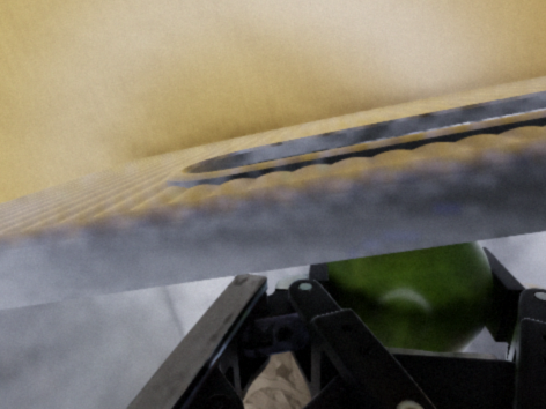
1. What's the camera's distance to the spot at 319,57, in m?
0.173 metres
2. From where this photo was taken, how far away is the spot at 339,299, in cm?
12.8 centimetres
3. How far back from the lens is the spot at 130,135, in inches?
7.8 inches
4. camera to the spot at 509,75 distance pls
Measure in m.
0.164 metres
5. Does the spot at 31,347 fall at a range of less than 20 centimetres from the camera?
yes
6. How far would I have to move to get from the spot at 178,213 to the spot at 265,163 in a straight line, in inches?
1.4 inches
